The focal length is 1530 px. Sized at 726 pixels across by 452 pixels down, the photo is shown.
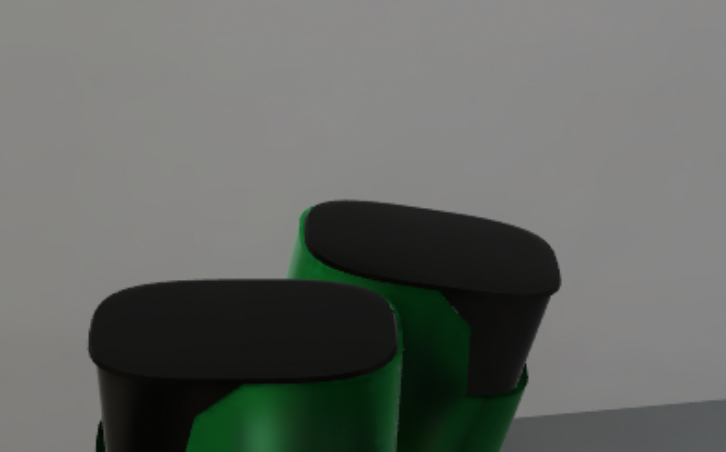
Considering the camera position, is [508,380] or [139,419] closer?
[139,419]

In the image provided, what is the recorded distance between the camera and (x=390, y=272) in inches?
4.49

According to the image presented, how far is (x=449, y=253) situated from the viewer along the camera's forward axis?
117 mm

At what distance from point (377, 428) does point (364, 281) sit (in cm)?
1.6

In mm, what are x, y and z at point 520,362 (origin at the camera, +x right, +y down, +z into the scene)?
(12, 11, 121)

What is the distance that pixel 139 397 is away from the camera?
0.098 metres

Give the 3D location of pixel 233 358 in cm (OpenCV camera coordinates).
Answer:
(-0.8, 0.8, 9.7)

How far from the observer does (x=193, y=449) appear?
100 mm

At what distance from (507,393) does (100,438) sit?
34mm

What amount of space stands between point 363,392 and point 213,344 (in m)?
0.010

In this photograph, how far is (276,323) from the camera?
0.329ft

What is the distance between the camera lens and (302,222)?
11.8 centimetres

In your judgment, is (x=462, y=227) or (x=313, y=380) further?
(x=462, y=227)

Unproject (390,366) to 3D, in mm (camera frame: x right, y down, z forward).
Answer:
(2, 9, 99)

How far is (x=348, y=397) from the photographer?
98 mm

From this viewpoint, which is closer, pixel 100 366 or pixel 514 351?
pixel 100 366

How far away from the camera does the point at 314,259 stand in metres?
0.114

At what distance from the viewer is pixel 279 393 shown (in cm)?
9.7
